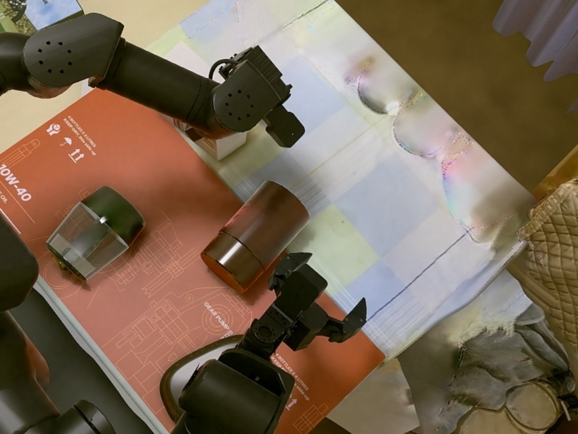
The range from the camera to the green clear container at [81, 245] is 132 centimetres.
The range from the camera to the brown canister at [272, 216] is 133 centimetres.
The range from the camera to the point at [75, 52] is 100 centimetres.
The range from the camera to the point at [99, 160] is 146 centimetres.
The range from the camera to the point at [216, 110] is 108 centimetres.
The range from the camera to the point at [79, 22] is 101 centimetres.
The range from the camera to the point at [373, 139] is 151 centimetres.
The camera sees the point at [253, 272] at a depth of 132 centimetres.
